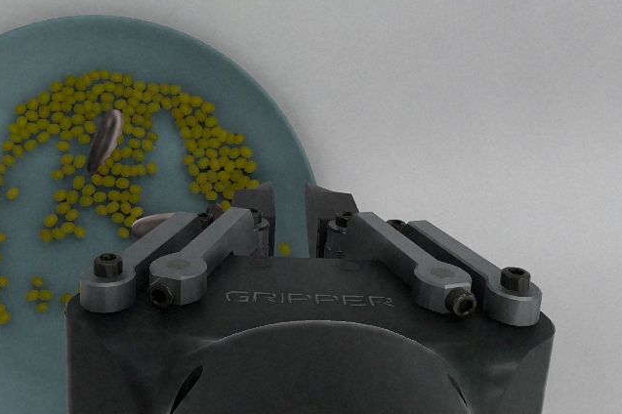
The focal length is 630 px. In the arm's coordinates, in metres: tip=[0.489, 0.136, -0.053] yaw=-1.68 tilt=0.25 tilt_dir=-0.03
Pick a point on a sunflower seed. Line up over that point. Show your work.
Sunflower seed: pixel (108, 120)
Spot straight below the gripper: (286, 183)
Error right in the image ≈ -0.075 m
Error up in the image ≈ 0.022 m
Image right, in the arm's axes = (cos(yaw), sin(yaw)) = (cos(-1.68), sin(-1.68)) = (-0.109, -0.994)
Image up, in the arm's axes = (-sin(yaw), cos(yaw)) = (0.994, -0.109)
Move = error right × image right + error up × image up = -0.075 × (-0.109, -0.994) + 0.022 × (0.994, -0.109) = (0.030, 0.072) m
New position = tip + move = (0.489, 0.136) + (0.030, 0.072) = (0.519, 0.208) m
Distance to move = √(0.030² + 0.072²) = 0.078 m
Lined up before moving (within 0.02 m)? 0.078 ≥ 0.02, so no
